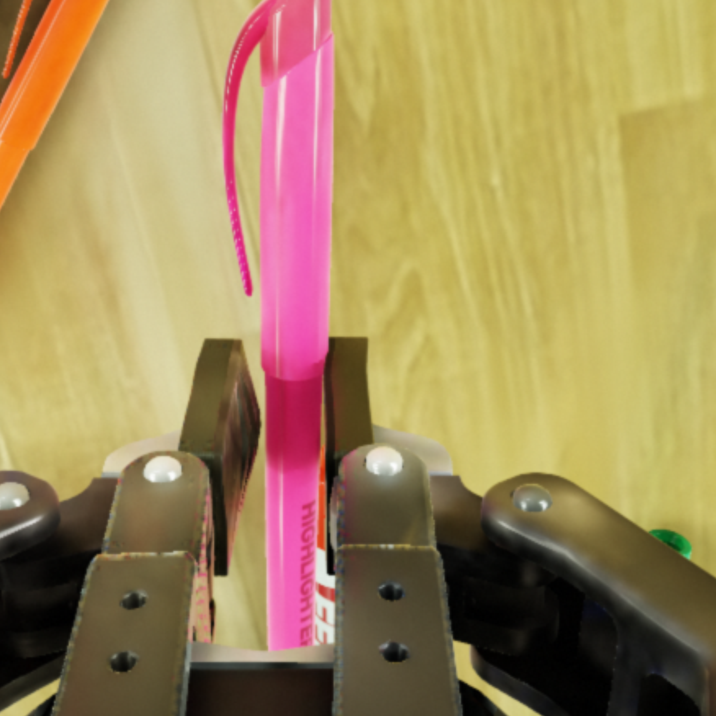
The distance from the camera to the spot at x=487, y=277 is 27.4 cm.
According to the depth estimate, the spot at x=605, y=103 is 25.5 cm from the camera.
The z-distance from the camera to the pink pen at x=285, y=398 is 17.6 cm.
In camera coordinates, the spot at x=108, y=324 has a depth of 27.8 cm.
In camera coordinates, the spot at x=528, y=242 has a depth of 27.0 cm.
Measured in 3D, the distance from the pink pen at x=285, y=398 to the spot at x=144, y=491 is 4.3 cm.
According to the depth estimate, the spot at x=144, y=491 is 13.7 cm from the camera.
